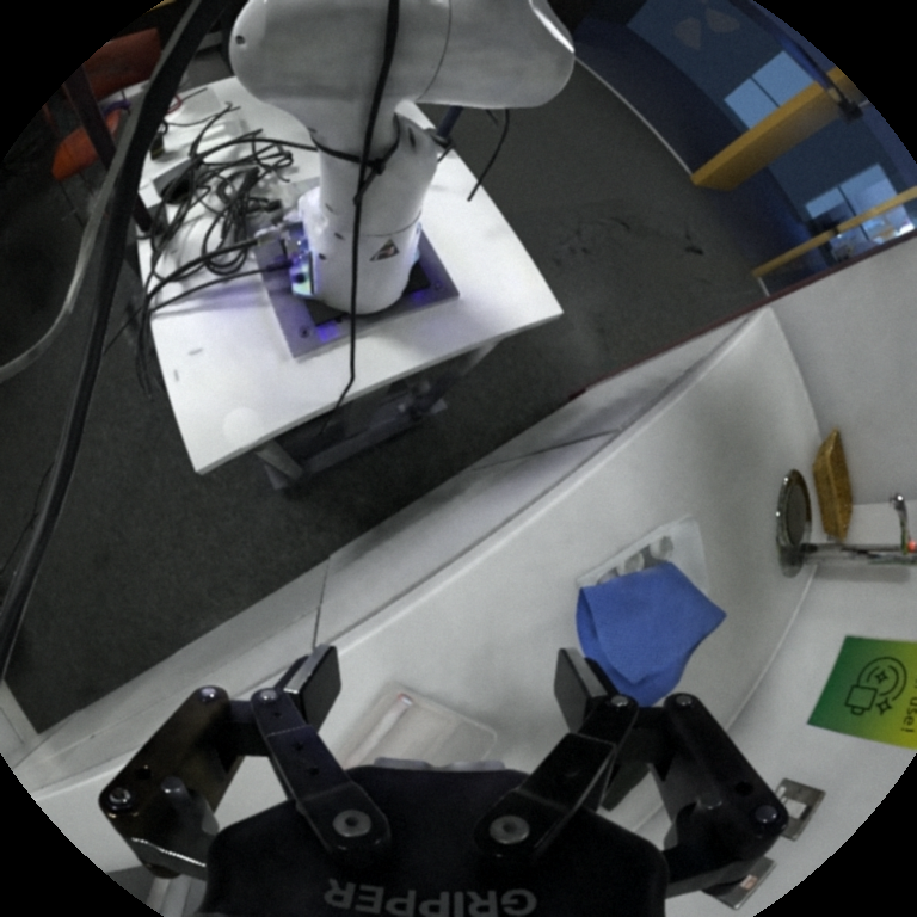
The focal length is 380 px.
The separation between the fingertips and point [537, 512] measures 9.1 in.
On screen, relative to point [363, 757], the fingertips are higher.
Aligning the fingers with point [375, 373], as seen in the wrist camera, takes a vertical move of 7.8 in up.
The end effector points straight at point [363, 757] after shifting 3.1 in to the left and 7.1 in down.
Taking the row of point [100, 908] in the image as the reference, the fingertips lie above it.
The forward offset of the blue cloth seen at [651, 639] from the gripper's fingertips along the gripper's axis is 5.6 in.
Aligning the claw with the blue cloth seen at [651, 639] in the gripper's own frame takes 7.0 in to the right and 3.1 in down.
